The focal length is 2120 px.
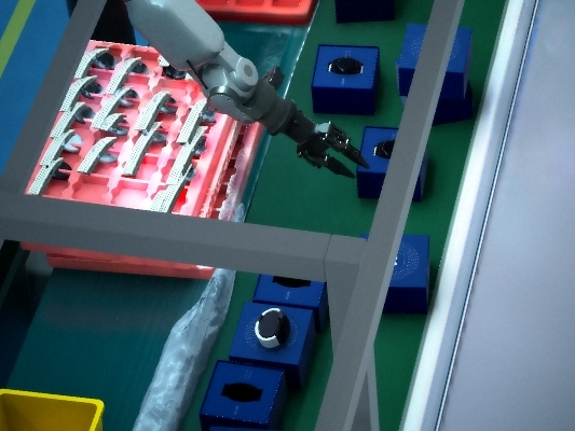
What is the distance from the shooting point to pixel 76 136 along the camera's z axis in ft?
13.214

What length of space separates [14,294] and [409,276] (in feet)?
3.639

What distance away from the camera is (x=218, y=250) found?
2367 millimetres

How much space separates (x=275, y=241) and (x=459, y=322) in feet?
4.845

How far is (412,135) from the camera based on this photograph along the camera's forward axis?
8.054 ft

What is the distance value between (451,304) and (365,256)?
150.4 cm

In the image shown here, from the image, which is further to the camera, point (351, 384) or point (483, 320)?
point (483, 320)

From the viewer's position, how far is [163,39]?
371.2cm

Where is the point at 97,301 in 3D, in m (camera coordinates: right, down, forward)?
(-0.351, 0.159, 3.919)

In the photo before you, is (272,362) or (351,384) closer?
(351,384)

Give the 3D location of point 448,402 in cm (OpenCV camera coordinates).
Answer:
(27.9, 32.5, 368.2)

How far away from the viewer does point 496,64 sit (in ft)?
13.862

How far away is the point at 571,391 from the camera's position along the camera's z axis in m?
3.678

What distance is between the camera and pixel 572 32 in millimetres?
4278

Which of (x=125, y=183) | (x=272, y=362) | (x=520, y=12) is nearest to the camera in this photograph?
(x=272, y=362)

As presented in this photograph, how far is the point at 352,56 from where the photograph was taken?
4178 millimetres

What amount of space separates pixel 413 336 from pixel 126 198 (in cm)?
59.7
